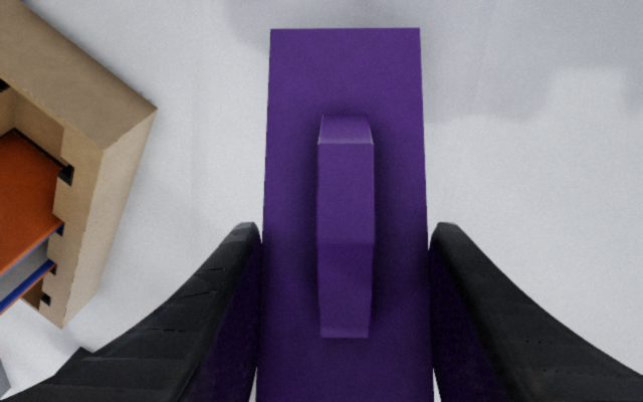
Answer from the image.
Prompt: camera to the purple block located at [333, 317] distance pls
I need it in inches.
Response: ~4.3 inches

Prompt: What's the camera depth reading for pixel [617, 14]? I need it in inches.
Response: ~4.9 inches

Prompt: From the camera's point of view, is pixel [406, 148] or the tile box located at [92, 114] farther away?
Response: The tile box located at [92, 114]

